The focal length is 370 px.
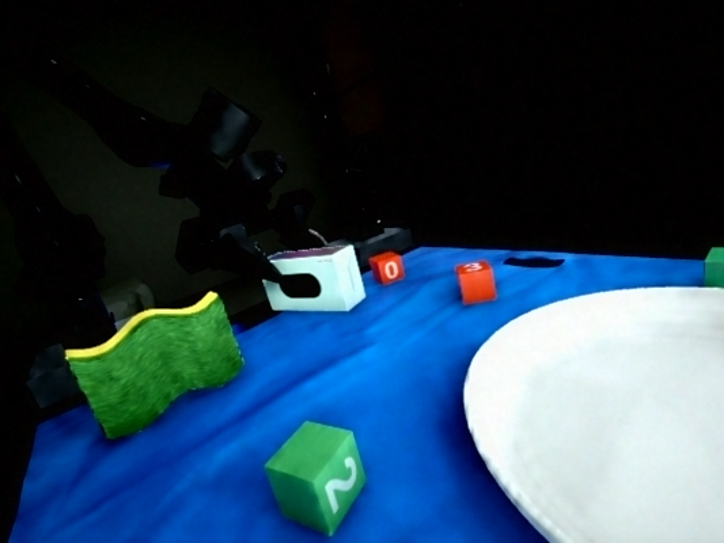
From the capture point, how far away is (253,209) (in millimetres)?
459

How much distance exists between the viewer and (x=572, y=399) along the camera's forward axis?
0.622 ft

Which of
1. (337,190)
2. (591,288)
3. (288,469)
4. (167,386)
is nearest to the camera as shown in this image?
(288,469)

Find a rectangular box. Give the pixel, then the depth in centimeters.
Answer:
[338, 270], 38.6 centimeters

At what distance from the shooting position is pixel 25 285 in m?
0.479

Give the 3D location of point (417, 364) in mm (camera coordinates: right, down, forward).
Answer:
(41, 67, 266)

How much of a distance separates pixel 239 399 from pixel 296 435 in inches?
4.79

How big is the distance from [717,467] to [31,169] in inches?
27.10

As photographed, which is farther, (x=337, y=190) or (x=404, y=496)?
(x=337, y=190)

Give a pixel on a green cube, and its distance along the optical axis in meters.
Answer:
[318,474], 0.151 meters

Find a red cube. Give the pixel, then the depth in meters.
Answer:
(379, 266), 0.442 meters

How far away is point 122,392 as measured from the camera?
0.264m

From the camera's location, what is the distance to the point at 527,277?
14.39 inches

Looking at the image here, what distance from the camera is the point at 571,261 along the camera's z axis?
0.371 m

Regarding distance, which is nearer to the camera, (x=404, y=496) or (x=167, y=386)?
(x=404, y=496)

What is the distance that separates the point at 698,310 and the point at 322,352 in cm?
26.4

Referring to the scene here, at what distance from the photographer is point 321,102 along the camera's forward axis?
73.6cm

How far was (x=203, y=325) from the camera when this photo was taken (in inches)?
11.57

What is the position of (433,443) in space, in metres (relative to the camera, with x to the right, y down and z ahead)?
(0.038, 0.090, 0.192)

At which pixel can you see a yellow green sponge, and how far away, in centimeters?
[174,357], 28.3 centimeters

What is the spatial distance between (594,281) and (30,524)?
1.394ft
